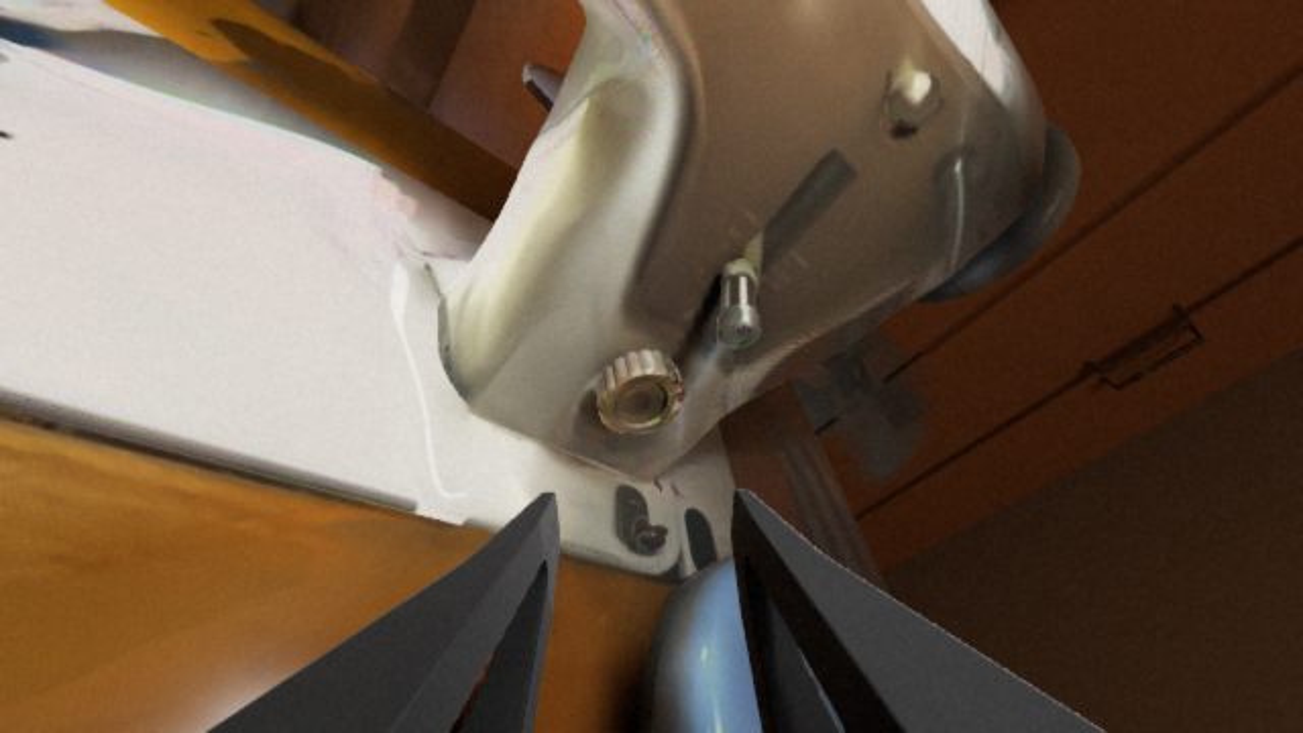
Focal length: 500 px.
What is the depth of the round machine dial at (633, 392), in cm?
15.9
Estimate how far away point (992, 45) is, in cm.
13.0
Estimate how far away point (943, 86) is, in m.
0.124
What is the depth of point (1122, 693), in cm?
97.8
